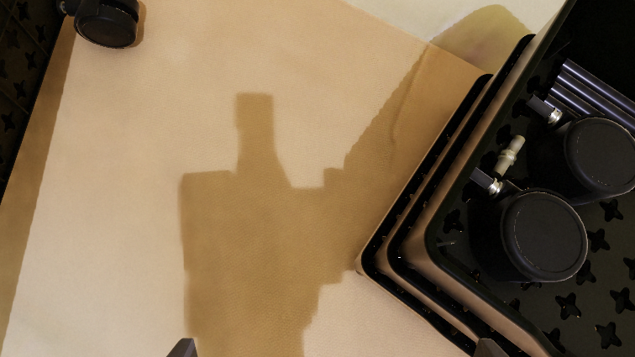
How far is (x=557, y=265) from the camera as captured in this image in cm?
20.0

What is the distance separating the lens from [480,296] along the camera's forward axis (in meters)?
0.172

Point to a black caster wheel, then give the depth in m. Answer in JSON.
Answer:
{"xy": [577, 154], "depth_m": 0.217}

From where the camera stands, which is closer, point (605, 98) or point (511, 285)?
point (511, 285)

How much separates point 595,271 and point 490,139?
0.379 ft

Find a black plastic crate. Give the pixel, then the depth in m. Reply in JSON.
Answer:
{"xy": [13, 52], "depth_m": 0.274}

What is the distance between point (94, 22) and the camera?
1.029 ft

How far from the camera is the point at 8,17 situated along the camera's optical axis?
264 mm

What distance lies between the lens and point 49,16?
31.0 centimetres

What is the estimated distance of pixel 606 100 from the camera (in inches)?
10.11

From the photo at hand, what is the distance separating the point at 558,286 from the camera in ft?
0.764

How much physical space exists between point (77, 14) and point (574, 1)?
336 millimetres

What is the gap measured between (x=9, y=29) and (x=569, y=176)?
354 millimetres

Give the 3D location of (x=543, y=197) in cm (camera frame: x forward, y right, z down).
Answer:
(20.8, 11.2, 0.9)

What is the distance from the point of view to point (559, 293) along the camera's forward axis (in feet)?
0.761

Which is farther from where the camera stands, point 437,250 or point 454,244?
point 454,244

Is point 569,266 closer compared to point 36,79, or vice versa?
point 569,266

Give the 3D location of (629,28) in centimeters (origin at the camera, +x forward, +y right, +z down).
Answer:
(23.7, 18.0, -8.7)

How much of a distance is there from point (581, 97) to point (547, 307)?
0.425ft
